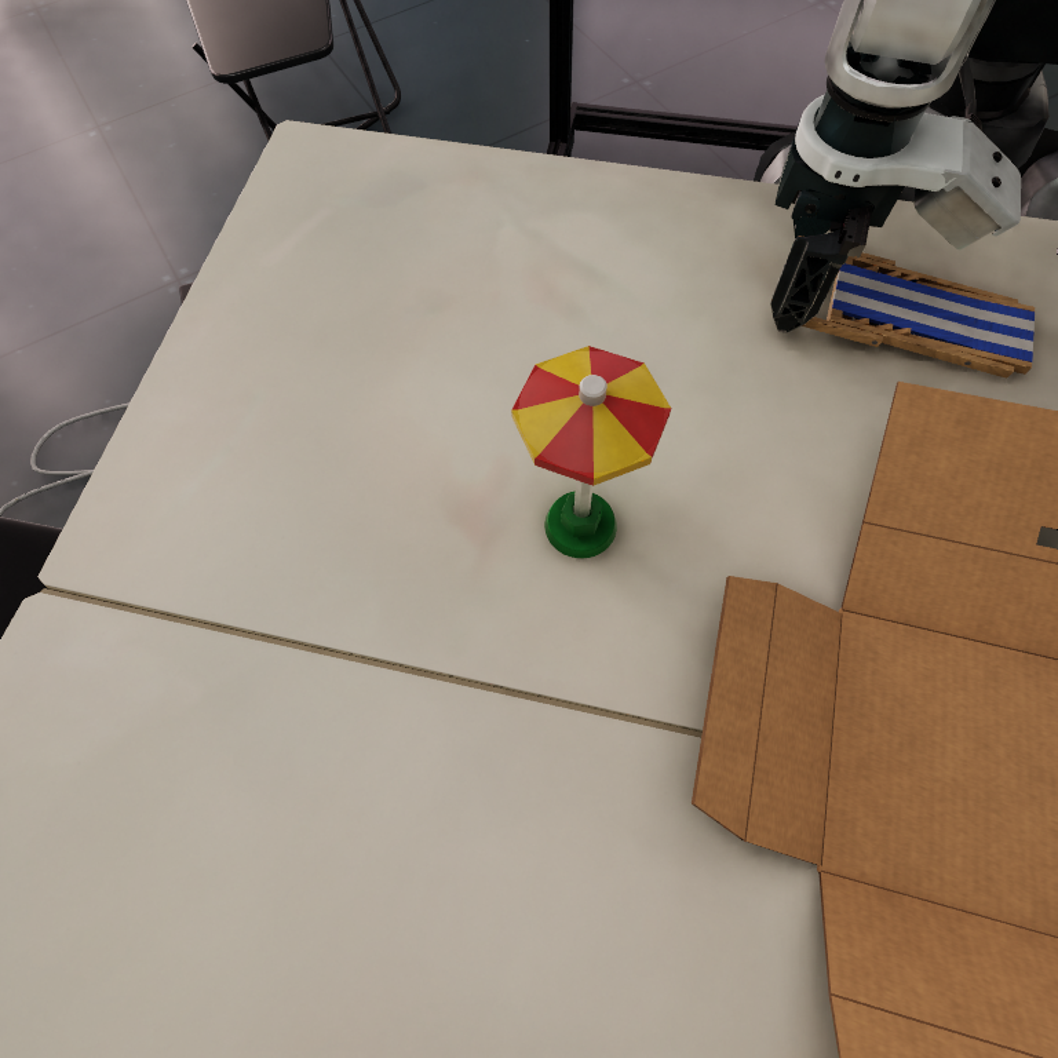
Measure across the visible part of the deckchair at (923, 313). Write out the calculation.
Physical size ~ 12.6 cm
Opposite edges: (833, 289), (1033, 344)
Size in pixels = sqrt((1033 - 833)**2 + (344 - 289)**2) = 207 px
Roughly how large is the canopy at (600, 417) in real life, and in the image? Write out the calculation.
Physical size ~ 6.2 cm
Opposite edges: (522, 390), (659, 438)
Size in pixels = sqrt((659 - 522)**2 + (438 - 390)**2) = 145 px
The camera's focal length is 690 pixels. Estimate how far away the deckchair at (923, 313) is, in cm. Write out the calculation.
Distance from the camera = focal length * physical size / size in pixels = 690 * 12.6 / 207 = 42.0 cm
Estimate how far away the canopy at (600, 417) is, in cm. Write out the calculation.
Distance from the camera = focal length * physical size / size in pixels = 690 * 6.2 / 145 = 29.5 cm
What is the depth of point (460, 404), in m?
0.44
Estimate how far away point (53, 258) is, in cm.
159.0
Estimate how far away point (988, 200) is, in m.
0.35
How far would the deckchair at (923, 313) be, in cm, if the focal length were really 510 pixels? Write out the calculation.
Distance from the camera = focal length * physical size / size in pixels = 510 * 12.6 / 207 = 31.0 cm
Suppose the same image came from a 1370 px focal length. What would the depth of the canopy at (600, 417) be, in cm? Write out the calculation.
Distance from the camera = focal length * physical size / size in pixels = 1370 * 6.2 / 145 = 58.6 cm
